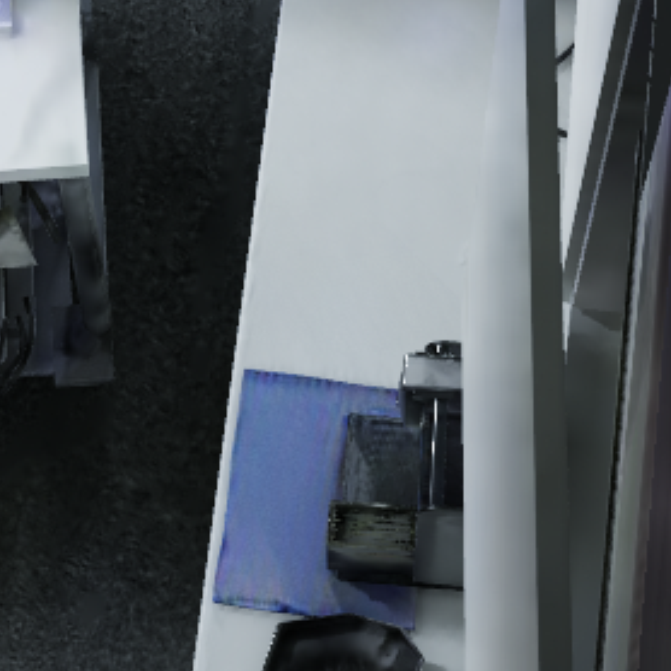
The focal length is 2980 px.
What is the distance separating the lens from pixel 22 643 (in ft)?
12.82

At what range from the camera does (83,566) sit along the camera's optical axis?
3945mm

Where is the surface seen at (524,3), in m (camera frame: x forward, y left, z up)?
(1.714, -0.109, 0.191)

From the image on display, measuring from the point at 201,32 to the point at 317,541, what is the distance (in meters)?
1.38

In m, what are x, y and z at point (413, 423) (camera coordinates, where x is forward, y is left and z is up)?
(2.853, -0.075, -0.084)

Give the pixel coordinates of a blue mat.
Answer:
[286,433]

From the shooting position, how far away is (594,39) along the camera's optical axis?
2195mm

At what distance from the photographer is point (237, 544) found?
301.5 cm

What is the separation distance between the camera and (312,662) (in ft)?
9.65

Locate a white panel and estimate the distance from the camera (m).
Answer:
[505,549], 1.844 m

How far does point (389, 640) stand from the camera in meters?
2.95

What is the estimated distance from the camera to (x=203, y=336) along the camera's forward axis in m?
4.06

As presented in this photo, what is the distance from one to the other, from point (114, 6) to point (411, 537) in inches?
59.81

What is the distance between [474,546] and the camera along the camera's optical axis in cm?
220.3

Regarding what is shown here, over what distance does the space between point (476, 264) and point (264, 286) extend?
0.94m
